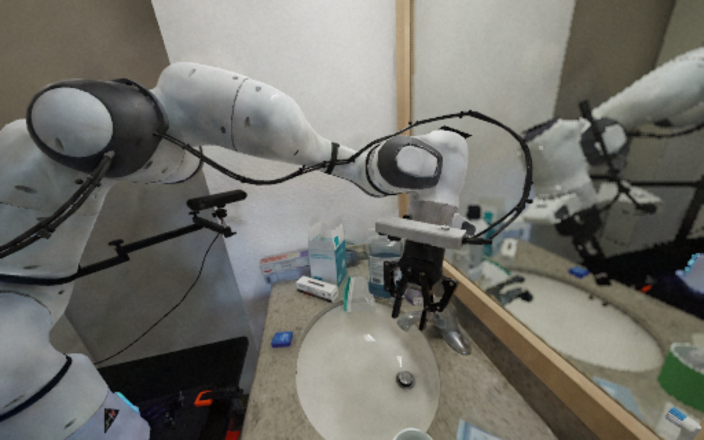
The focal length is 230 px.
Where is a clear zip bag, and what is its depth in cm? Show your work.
Location: (358, 290)
Endpoints: (343, 294), (372, 294)
Size in the image = 372 - 343 = 29 px
Actual size ≈ 10.1 cm
Distance = focal length * actual size / size in the image = 230 * 10.1 / 29 = 80.1 cm
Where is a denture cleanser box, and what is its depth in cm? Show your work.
Location: (323, 267)
Endpoints: (308, 255), (346, 253)
Size in the image = sqrt((346 - 308)^2 + (255 - 253)^2) = 38 px
Actual size ≈ 14.1 cm
Distance = focal length * actual size / size in the image = 230 * 14.1 / 38 = 85.3 cm
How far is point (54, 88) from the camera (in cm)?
22.7
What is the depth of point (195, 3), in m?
0.657
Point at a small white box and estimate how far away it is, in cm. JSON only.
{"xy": [308, 285], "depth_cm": 80.1}
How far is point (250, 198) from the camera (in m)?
0.858
